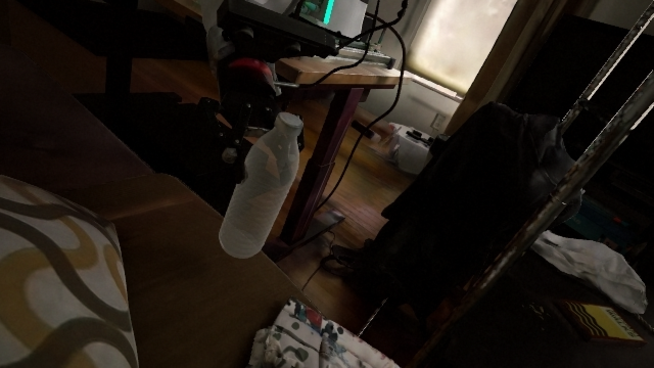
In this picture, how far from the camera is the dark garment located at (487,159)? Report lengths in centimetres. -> approximately 107.2 cm
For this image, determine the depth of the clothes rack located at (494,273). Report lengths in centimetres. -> approximately 53.2 cm
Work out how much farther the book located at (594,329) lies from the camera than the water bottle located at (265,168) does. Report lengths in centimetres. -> approximately 37.4 cm
